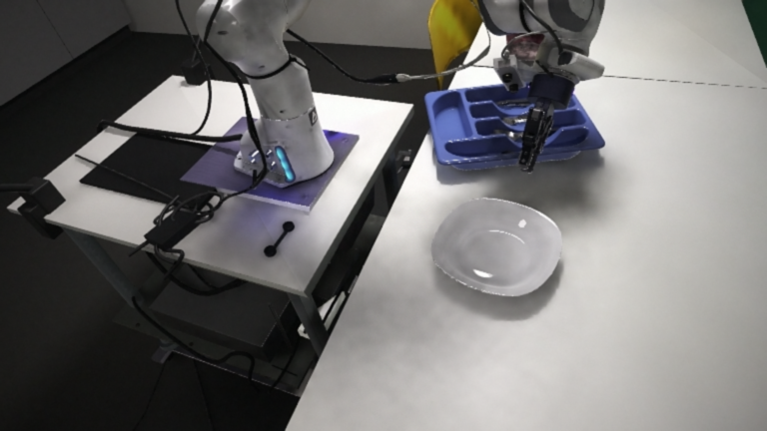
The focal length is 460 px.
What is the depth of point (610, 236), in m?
0.834
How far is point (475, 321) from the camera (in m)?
0.743
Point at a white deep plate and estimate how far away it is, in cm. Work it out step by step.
Position in the image: (475, 247)
Endpoints: (440, 225), (555, 268)
Apparent size = √((555 - 440)² + (268 - 225)²) = 123 px
Actual size ≈ 21.0 cm
Depth = focal length · actual size / apparent size = 460 · 21.0 / 123 = 78.5 cm
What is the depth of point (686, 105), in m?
1.081
